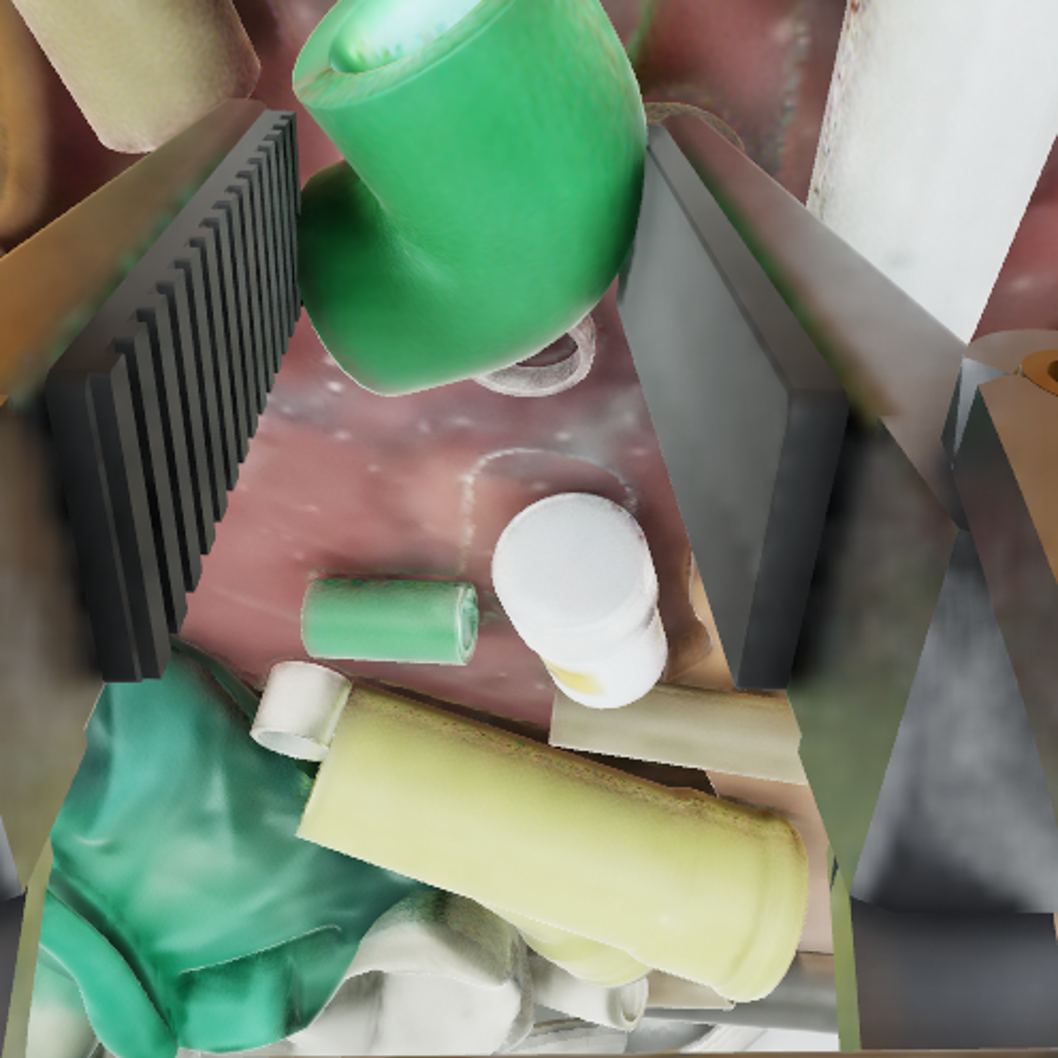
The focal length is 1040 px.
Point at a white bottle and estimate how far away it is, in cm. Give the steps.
Pixel: (566, 594)
Endpoints: (512, 622), (656, 581)
Size in the image = √((656 − 512)² + (622 − 581)²) = 150 px
Physical size ≈ 3.1 cm
Depth = focal length × physical size / size in the image = 1040 × 3.1 / 150 = 21.5 cm
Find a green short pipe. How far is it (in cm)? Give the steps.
Pixel: (370, 626)
Endpoints: (301, 618), (477, 623)
Size in the image = √((477 − 301)² + (623 − 618)²) = 176 px
Physical size ≈ 4.5 cm
Depth = focal length × physical size / size in the image = 1040 × 4.5 / 176 = 26.6 cm
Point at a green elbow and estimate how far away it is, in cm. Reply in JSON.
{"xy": [510, 30], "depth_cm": 8.2}
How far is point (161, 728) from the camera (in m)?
0.307
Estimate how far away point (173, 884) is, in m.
0.327
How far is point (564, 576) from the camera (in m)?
0.212
